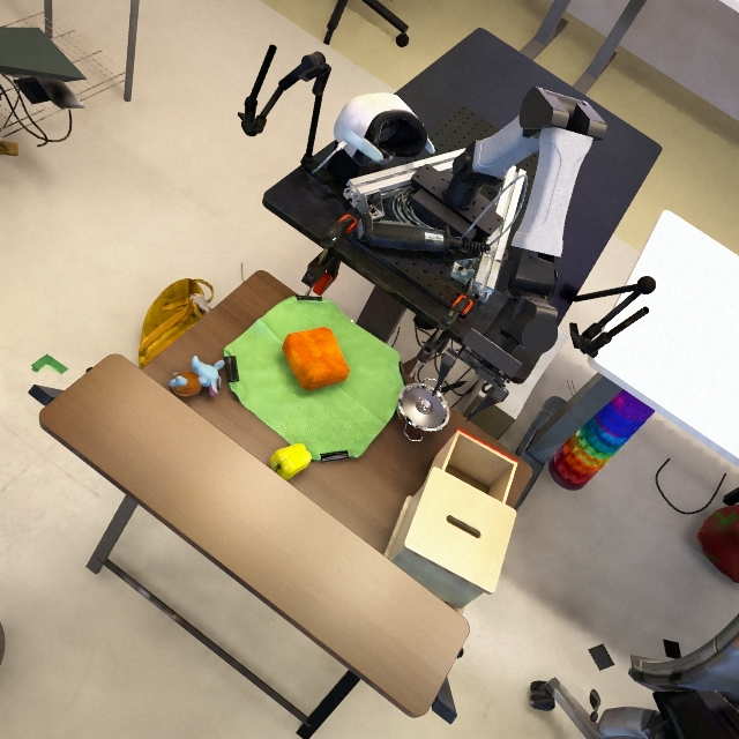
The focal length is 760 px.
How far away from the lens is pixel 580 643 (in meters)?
2.001

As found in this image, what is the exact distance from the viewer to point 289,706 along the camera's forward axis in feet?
5.370

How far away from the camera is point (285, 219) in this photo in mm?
1442

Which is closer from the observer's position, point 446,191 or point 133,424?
point 133,424

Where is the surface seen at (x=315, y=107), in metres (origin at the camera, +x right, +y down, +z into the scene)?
(-0.100, -0.488, 1.425)

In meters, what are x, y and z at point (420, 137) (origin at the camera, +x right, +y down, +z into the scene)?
(0.100, -0.453, 1.494)

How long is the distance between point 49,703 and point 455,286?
1.166 metres

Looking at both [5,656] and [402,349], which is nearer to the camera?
[5,656]

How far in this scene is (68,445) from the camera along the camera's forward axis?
3.254ft

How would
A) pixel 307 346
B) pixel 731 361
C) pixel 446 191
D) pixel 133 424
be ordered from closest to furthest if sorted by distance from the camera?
pixel 133 424, pixel 307 346, pixel 446 191, pixel 731 361

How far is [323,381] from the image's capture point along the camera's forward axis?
4.242 ft

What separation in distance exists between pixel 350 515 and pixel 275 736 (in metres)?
0.728

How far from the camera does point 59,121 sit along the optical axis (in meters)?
2.453

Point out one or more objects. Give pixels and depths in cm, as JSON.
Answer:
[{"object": "wooden chest", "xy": [469, 494], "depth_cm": 117.0}, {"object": "yellow bell pepper", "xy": [285, 456], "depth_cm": 117.9}, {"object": "orange block", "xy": [311, 366], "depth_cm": 128.0}, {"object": "silver cookware", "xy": [416, 397], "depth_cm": 134.1}]

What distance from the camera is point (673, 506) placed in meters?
2.361

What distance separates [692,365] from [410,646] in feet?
3.265

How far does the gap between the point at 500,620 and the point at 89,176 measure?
1.777 meters

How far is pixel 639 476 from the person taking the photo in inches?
94.23
